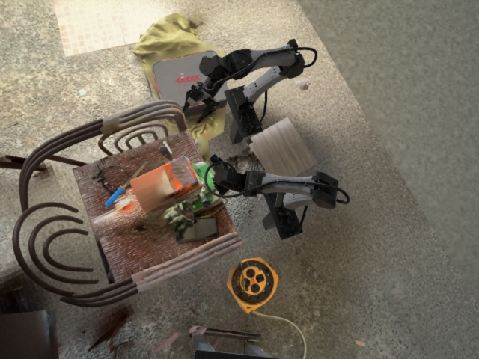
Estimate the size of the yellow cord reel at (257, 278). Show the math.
True span ≈ 26.0 cm
Edges: (233, 295), (279, 265)
Span in pixels = √((279 − 233)² + (295 − 265)²) = 55 px
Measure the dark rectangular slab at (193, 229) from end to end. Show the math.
True span ≈ 15.8 cm
Edges: (178, 231), (217, 227)
Span in pixels = √((217 − 178)² + (231 − 227)²) = 39 px
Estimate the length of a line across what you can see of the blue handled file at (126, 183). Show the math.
True span ≈ 23.8 cm
Edges: (106, 206), (146, 161)
Span in pixels = √((146 − 106)² + (206 − 161)²) = 60 px
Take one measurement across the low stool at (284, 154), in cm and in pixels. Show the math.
True span ≈ 26.3 cm
Edges: (266, 128), (297, 174)
Span in pixels = √((297 − 266)² + (174 − 128)²) = 55 px
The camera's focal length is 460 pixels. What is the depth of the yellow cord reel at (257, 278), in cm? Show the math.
Distance = focal length × true span ÷ span in pixels = 460 × 26.0 ÷ 55 = 217.5 cm
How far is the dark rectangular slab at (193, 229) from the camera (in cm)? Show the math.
Distance = focal length × true span ÷ span in pixels = 460 × 15.8 ÷ 39 = 186.4 cm
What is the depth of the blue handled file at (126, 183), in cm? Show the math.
Distance = focal length × true span ÷ span in pixels = 460 × 23.8 ÷ 60 = 182.5 cm
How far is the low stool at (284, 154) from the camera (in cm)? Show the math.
Distance = focal length × true span ÷ span in pixels = 460 × 26.3 ÷ 55 = 220.0 cm
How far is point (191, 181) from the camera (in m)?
1.562
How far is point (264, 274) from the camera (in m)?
2.124
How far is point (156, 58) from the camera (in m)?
2.394
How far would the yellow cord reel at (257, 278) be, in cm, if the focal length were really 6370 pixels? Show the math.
Distance = focal length × true span ÷ span in pixels = 6370 × 26.0 ÷ 55 = 3011.3 cm
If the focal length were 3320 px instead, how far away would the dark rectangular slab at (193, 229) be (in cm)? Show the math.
Distance = focal length × true span ÷ span in pixels = 3320 × 15.8 ÷ 39 = 1345.0 cm
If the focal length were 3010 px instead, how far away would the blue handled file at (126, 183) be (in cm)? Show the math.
Distance = focal length × true span ÷ span in pixels = 3010 × 23.8 ÷ 60 = 1194.0 cm
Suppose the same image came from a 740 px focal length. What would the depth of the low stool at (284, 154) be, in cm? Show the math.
Distance = focal length × true span ÷ span in pixels = 740 × 26.3 ÷ 55 = 353.9 cm
